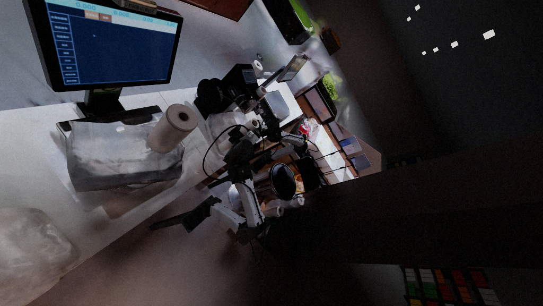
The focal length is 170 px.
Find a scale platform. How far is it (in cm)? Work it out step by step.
Position in the image: (274, 97)
Edges: (269, 91), (285, 118)
Apparent size = √((285 − 269)² + (118 − 91)²) = 31 px
Physical size ≈ 31.8 cm
Distance = focal length × physical size / apparent size = 170 × 31.8 / 31 = 174.4 cm
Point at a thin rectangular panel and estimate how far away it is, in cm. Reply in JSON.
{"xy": [293, 67], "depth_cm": 152.4}
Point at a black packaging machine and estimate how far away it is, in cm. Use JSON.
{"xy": [242, 79], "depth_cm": 104.6}
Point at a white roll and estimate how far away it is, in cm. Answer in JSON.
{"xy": [277, 213], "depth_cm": 194.1}
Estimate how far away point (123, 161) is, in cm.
67.8
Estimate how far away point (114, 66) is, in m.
0.543
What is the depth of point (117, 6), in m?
0.443
